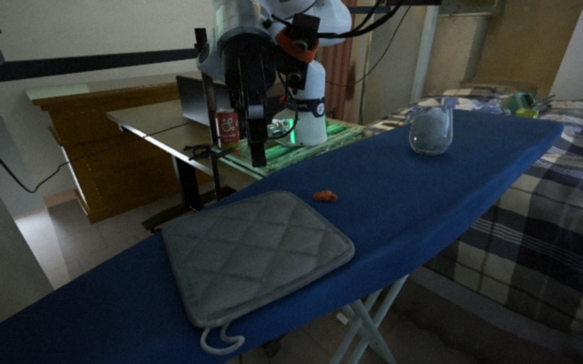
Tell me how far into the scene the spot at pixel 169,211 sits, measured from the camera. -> 1.799m
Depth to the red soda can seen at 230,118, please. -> 0.815m
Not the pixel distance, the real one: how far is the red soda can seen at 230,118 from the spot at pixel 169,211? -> 1.209m
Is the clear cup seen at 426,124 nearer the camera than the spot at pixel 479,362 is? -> yes
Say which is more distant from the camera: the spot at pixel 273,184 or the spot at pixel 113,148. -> the spot at pixel 113,148
